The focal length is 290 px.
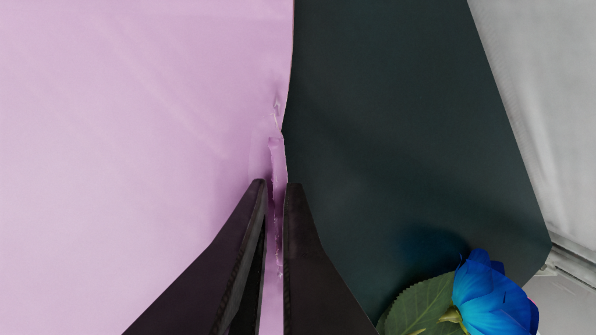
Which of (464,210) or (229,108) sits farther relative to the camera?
(464,210)

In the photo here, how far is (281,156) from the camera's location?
3.77 inches

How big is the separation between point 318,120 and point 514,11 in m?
0.141

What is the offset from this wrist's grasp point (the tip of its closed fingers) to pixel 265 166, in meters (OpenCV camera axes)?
(-0.004, -0.009, 0.000)

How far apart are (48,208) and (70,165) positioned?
1.8 centimetres

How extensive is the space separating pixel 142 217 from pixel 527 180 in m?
0.263

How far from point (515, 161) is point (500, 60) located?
74 mm

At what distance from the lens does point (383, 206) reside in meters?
0.179

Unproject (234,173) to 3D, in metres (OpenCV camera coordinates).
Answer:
(-0.023, 0.002, 0.103)

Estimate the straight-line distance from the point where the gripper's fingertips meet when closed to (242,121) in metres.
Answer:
0.027

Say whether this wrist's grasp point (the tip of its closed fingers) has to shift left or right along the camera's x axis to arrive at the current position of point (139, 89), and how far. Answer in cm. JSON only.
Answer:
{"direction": "left", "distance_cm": 4.2}

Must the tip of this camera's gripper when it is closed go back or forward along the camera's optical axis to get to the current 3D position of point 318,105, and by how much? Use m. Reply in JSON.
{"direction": "forward", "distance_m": 0.039}

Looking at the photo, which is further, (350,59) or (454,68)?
(454,68)

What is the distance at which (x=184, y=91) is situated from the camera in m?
0.093

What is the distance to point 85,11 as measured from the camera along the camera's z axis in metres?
0.083

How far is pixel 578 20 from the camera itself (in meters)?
0.150

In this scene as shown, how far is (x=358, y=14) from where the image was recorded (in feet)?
0.441

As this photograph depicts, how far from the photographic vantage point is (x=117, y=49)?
87 millimetres

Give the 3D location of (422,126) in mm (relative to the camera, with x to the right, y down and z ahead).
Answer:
(73, -24, 169)

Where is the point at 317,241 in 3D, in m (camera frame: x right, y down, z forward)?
(0.005, 0.018, 0.070)

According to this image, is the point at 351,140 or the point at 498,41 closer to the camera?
the point at 351,140

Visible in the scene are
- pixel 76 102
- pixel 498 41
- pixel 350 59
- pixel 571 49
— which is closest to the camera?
pixel 76 102

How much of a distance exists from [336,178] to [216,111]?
0.084 meters

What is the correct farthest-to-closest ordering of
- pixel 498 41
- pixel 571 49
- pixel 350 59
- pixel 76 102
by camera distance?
pixel 498 41
pixel 571 49
pixel 350 59
pixel 76 102

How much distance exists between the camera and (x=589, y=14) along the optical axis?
0.472ft

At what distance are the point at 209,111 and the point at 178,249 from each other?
54 millimetres

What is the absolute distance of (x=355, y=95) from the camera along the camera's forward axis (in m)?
0.147
